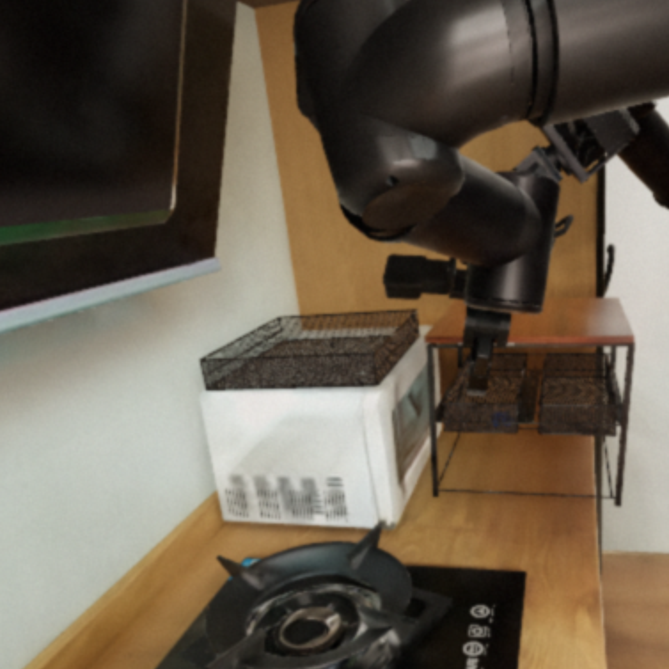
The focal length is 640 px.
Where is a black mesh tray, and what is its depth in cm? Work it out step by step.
Position in the image: (288, 364)
Opposite edges: (199, 358), (411, 346)
Span in pixels = √((411 − 199)² + (358 − 346)²) = 212 px
True span ≈ 33.8 cm
Depth = focal length × true span ÷ span in pixels = 640 × 33.8 ÷ 212 = 102.0 cm
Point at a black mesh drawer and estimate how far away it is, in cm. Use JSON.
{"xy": [590, 400], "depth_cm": 110.6}
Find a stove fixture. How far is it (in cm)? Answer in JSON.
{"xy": [355, 556], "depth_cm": 80.7}
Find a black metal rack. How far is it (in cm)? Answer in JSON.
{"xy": [621, 421], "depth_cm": 94.3}
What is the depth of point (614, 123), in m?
0.837
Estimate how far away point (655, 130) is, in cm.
92.5
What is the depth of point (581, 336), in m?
0.913
